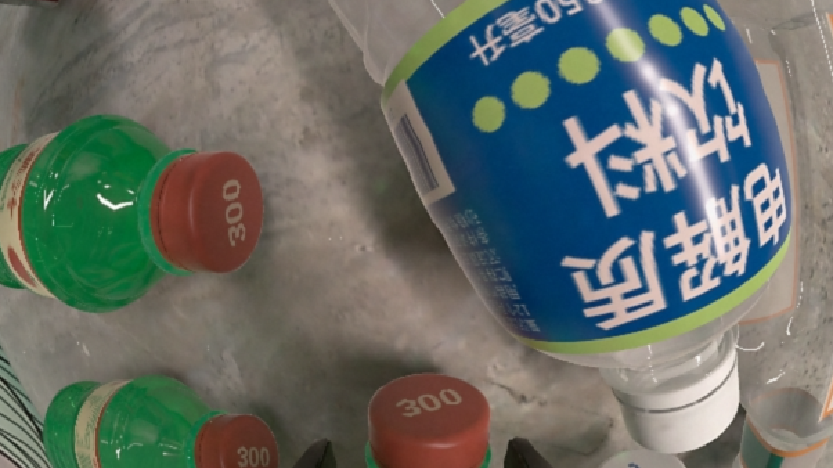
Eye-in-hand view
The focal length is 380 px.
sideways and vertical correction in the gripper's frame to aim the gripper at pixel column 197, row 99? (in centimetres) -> Left: 7.6 cm; up: 9.3 cm.
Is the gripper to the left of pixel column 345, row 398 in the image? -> No.
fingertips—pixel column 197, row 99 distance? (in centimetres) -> 13.5 cm.
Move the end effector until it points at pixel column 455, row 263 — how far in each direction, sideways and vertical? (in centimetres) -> Right: 1.1 cm; up: 4.1 cm.
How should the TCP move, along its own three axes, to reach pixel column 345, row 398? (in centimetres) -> Left: 2.6 cm; down: 1.1 cm; forward: 3.2 cm.
